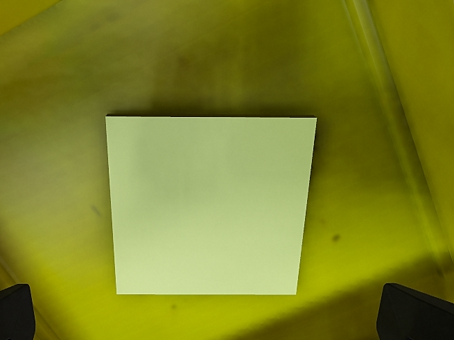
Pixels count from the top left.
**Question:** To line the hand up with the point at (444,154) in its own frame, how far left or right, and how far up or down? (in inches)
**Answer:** It's 3.2 in right and 1.0 in up.

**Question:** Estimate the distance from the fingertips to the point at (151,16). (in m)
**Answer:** I estimate 0.101 m.

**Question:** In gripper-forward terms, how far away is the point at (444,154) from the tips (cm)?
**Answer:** About 4.9 cm.

